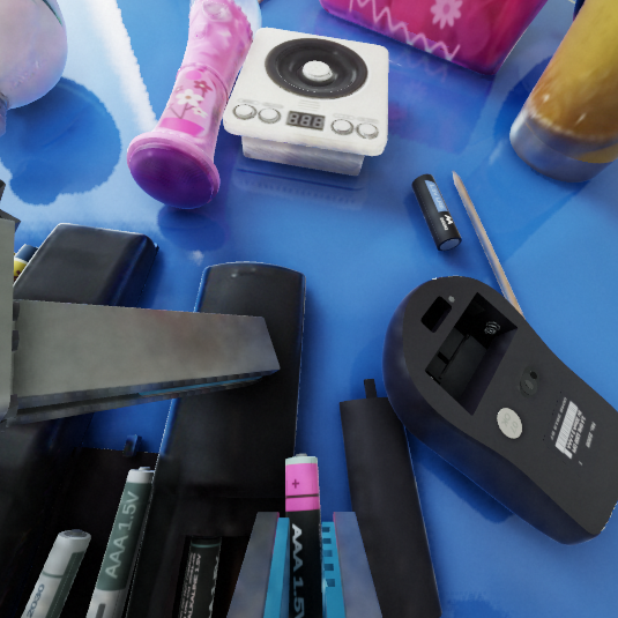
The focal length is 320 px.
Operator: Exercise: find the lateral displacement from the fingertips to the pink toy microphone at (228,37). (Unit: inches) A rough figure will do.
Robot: left by 2 inches
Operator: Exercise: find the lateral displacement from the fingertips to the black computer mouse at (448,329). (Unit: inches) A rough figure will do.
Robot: right by 2 inches
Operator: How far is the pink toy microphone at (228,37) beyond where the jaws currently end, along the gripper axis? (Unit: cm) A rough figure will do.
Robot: approx. 11 centimetres
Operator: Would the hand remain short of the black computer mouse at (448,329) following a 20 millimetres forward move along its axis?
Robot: yes
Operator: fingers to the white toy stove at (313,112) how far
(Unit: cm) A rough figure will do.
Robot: approx. 21 centimetres
